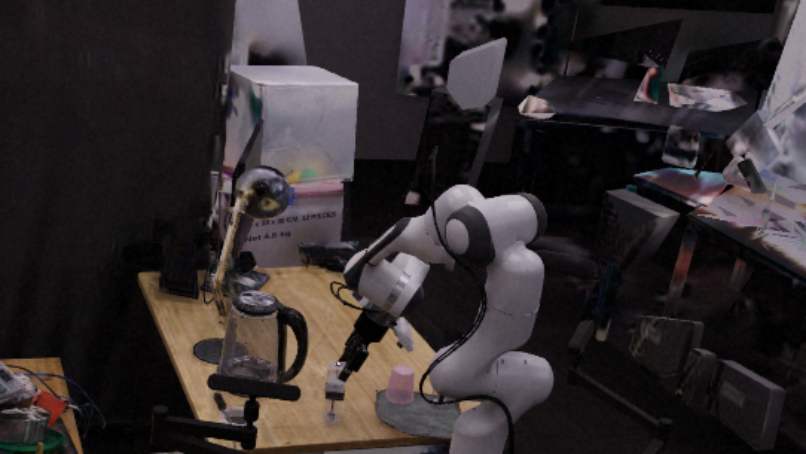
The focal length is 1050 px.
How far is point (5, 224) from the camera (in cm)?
338.3
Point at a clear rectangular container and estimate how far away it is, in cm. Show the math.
Position in the image: (332, 411)
Edge pixels: (330, 424), (338, 361)
Size in pixels = √((338 - 330)² + (424 - 361)²) = 64 px
True size ≈ 16.3 cm
Distance = focal length · true size / size in pixels = 1050 · 16.3 / 64 = 267.4 cm
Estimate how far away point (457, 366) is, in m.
2.112
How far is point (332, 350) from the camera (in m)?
2.965
